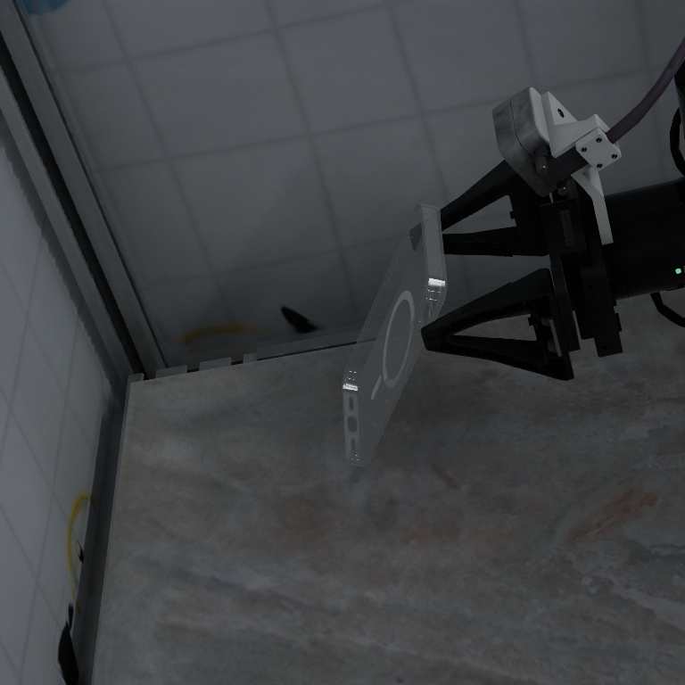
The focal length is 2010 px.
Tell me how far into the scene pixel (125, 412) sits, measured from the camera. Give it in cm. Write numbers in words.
One hundred thirty centimetres.
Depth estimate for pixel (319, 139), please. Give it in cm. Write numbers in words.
One hundred twenty-six centimetres.
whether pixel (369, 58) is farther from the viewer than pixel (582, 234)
Yes.
